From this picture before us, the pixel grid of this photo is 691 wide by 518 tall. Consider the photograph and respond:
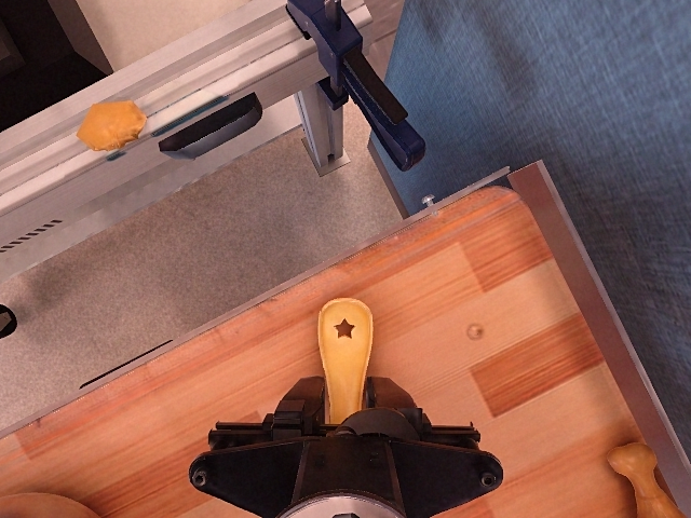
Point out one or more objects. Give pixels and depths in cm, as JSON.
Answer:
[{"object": "yellow brush", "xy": [346, 387], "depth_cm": 19.6}, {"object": "chicken drumstick", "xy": [641, 454], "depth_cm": 20.1}]

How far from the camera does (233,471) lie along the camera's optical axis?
132 mm

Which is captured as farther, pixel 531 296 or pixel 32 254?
pixel 32 254

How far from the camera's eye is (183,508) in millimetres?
213

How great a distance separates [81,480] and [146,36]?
0.258 meters

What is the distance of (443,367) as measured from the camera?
0.213 metres

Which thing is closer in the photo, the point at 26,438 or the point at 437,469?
the point at 437,469

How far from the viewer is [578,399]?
0.213 meters

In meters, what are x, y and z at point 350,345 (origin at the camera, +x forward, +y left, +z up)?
(0.198, -0.002, -0.042)

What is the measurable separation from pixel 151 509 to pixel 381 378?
0.460 feet

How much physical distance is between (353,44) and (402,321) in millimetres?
134

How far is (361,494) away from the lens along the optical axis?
9.1 centimetres

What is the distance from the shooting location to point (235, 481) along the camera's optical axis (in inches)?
5.21

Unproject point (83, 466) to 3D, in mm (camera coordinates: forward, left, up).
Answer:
(212, 135, -107)

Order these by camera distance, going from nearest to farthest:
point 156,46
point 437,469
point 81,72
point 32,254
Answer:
1. point 437,469
2. point 81,72
3. point 156,46
4. point 32,254

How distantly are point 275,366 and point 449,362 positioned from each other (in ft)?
0.293

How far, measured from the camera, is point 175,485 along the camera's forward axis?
0.213 metres

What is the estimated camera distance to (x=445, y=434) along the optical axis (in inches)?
5.89
